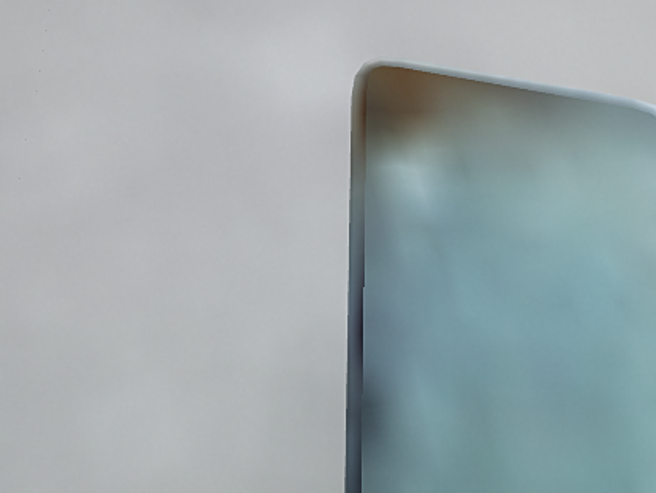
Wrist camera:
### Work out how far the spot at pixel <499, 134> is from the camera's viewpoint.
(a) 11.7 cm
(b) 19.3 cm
(a) 11.7 cm

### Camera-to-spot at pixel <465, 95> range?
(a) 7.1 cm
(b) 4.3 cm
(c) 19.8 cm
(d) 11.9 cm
(d) 11.9 cm

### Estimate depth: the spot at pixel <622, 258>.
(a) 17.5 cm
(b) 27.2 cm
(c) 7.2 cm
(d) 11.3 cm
(d) 11.3 cm

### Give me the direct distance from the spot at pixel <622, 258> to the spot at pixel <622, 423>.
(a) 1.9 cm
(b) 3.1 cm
(a) 1.9 cm

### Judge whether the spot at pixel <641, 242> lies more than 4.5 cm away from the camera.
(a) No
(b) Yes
(b) Yes

